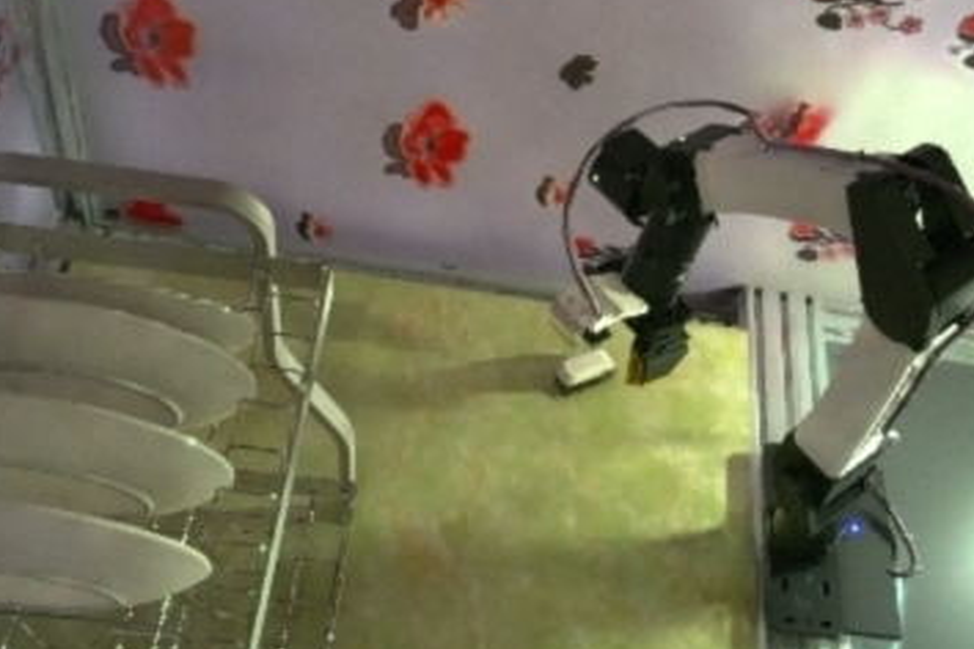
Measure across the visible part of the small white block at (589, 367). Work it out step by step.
Physical size ≈ 6.2 cm
Edges: (555, 384), (610, 357)
Size in pixels = √((610 - 555)² + (384 - 357)²) = 61 px
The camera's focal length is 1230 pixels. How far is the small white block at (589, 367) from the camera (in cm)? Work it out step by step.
Distance from the camera = focal length · physical size / size in pixels = 1230 · 6.2 / 61 = 125.0 cm
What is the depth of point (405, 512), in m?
1.135
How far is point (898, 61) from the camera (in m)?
1.161
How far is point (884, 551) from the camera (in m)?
1.202
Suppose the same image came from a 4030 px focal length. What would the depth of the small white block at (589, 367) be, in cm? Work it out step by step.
Distance from the camera = focal length · physical size / size in pixels = 4030 · 6.2 / 61 = 409.6 cm
